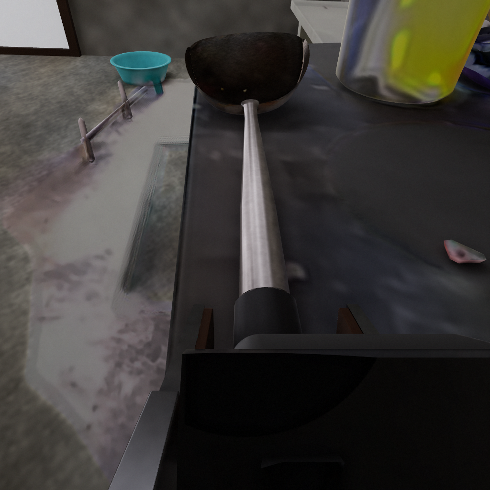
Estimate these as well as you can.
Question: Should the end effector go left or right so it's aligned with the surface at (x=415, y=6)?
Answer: right

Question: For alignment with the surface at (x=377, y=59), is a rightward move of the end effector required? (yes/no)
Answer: yes

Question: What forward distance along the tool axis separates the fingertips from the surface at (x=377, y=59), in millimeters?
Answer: 214 mm

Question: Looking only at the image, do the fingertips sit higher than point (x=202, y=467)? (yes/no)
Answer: yes

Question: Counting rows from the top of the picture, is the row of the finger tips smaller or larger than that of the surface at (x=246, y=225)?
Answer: larger

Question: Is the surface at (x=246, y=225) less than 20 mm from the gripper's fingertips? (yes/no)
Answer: no

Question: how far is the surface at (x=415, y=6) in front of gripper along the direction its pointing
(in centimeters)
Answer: 19.0 cm

